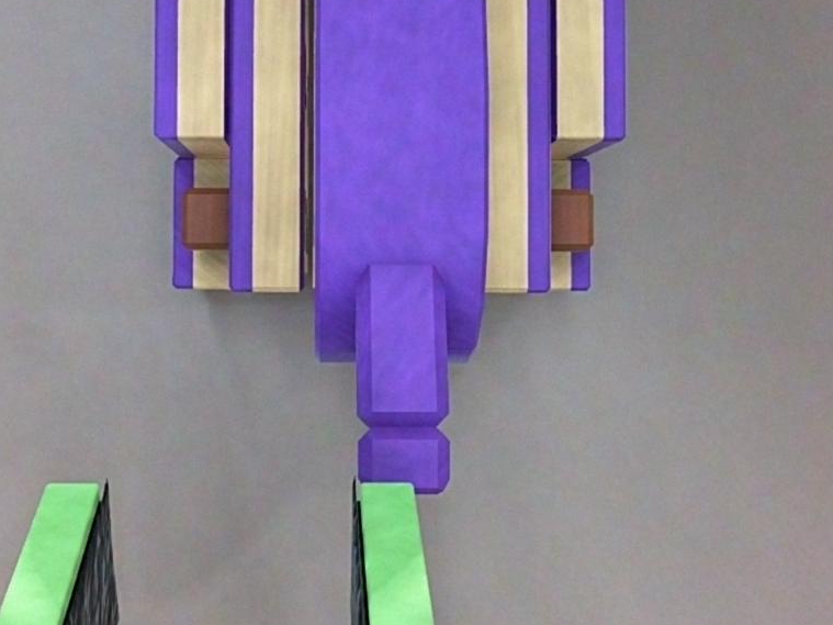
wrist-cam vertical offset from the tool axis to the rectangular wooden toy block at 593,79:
up: 3.3 centimeters
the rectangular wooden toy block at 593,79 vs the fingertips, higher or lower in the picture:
higher
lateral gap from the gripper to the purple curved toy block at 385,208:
right: 2.3 centimeters
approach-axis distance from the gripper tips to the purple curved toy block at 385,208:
6.6 centimeters
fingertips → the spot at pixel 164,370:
18.4 centimeters
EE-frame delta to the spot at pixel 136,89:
left: 4.2 centimeters; up: 0.4 centimeters; forward: 20.2 centimeters
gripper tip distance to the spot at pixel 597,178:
21.3 centimeters
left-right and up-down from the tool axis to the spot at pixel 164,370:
left: 3.3 centimeters; down: 7.1 centimeters
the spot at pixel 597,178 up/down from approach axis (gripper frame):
down: 2.0 centimeters
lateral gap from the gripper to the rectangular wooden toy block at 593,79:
right: 6.9 centimeters
